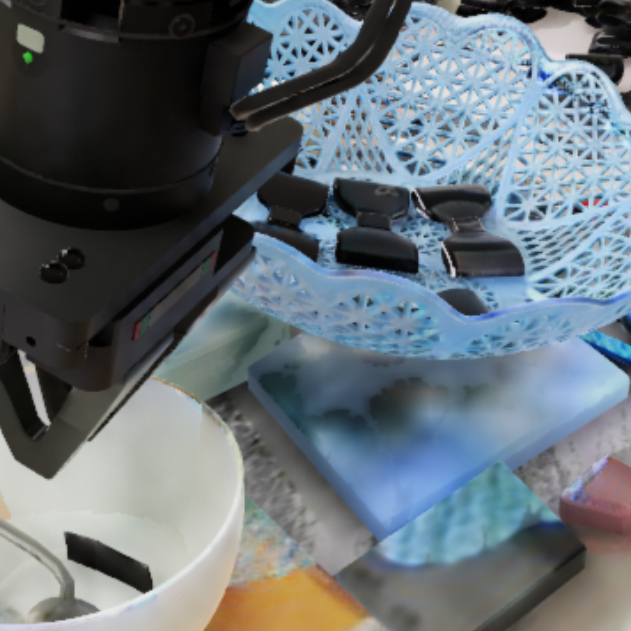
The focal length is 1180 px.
Which is the more distant of the metal utensil near x=73, y=608 and the light blue lattice basket near x=543, y=325?
The light blue lattice basket
I'd like the distance from the camera to the bow near x=374, y=229. Answer in cm.
50.8 centimetres
please estimate depth for the point at x=116, y=468
Answer in cm.
37.2 centimetres
In three-dimensional space, how far apart are the light blue lattice basket near x=543, y=325 and the metal utensil near x=73, y=608, in cm?
17.2 centimetres
Measured from the camera, is the point at x=392, y=560 farther than the point at x=619, y=422? Answer yes or no.
No
What distance separates the point at x=266, y=323 from the camera, in cm?
46.2 centimetres
What distance separates the point at x=374, y=449 from the camera, in cm?
41.6 centimetres
Let me know the depth of the point at x=109, y=335. Answer in cm.
23.9 centimetres
